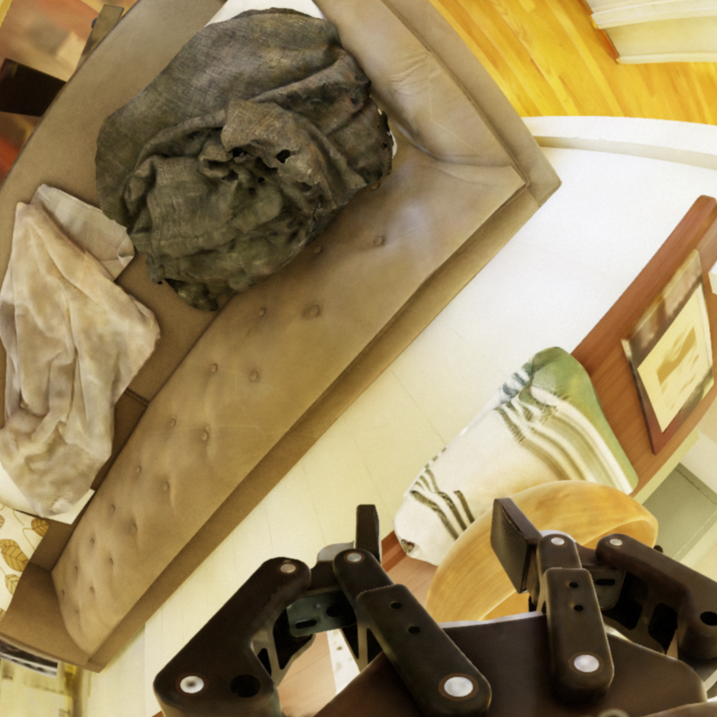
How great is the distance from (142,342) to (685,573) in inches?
35.06

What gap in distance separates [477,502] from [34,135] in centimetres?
99.6

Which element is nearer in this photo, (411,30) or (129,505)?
(411,30)

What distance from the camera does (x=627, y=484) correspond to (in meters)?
0.512

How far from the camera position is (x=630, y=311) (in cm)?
39.1

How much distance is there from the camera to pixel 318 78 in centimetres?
50.3

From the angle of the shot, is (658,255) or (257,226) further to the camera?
(257,226)

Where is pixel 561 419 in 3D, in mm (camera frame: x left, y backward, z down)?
(-206, -393, 61)

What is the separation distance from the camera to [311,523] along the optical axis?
684 mm

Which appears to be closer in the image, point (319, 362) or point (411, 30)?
point (411, 30)

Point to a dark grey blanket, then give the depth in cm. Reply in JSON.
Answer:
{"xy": [294, 158], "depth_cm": 50.0}

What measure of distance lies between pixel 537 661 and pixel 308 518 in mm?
680

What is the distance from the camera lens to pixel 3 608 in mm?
717

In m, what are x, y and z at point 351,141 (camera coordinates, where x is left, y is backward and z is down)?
(0.014, -0.593, -0.332)

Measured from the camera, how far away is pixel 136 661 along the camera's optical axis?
87.2 centimetres

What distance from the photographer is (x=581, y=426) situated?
40.6 centimetres

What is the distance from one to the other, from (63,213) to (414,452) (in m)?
0.790

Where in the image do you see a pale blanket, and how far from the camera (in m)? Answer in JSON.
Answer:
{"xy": [68, 336], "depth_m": 0.732}

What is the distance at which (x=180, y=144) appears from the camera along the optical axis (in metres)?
0.520
